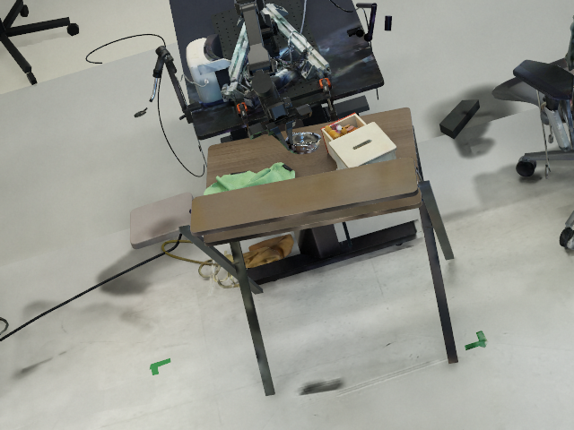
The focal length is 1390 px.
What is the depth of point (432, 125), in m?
5.234
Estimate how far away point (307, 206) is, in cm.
374.4
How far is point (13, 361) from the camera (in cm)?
478.4
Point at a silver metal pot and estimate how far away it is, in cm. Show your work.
Position in the image: (301, 141)
Opposite edges: (287, 143), (319, 143)
Apparent size = 319 - 287 = 32 px
Physical size ≈ 9.0 cm
Depth = focal length * physical size / apparent size = 1390 * 9.0 / 32 = 390.9 cm
